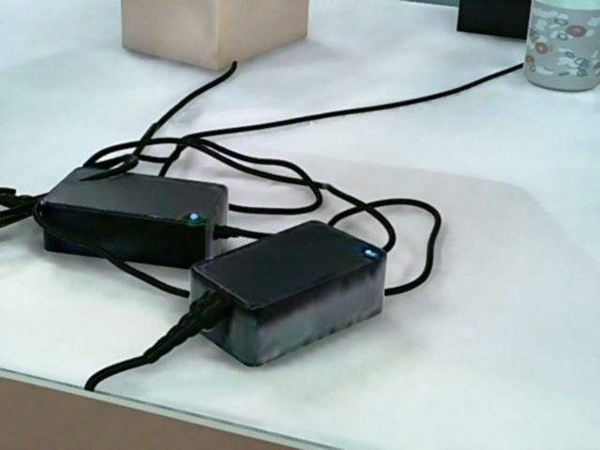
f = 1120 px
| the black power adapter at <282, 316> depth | 18.9 inches |
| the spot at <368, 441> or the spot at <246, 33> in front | The spot at <368, 441> |
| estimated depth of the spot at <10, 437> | 16.7 inches |
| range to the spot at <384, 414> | 17.9 inches |
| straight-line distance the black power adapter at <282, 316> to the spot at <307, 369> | 1.0 inches |
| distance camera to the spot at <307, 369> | 19.0 inches |
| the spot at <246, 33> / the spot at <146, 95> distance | 4.5 inches |
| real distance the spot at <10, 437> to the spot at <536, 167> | 15.8 inches |
